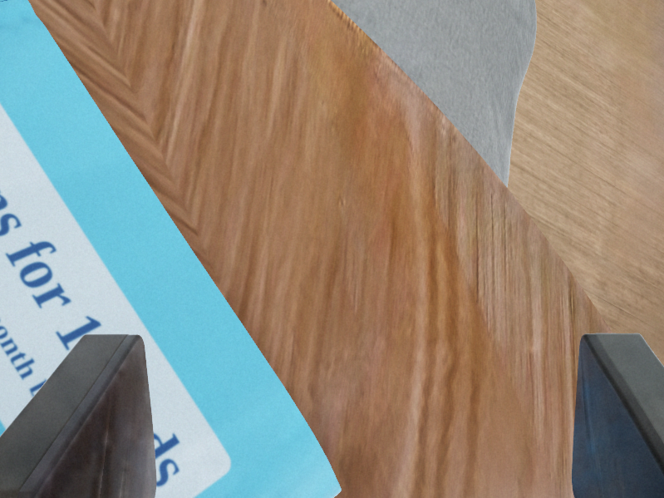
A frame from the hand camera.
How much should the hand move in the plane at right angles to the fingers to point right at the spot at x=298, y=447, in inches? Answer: Left 0.8 in; down 2.5 in
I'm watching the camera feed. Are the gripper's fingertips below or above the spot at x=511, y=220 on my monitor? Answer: Below
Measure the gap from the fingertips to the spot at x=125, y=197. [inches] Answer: Roughly 5.5 in
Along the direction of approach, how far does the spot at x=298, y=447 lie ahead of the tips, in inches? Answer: Roughly 4.1 in
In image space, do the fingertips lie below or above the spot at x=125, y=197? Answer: Below
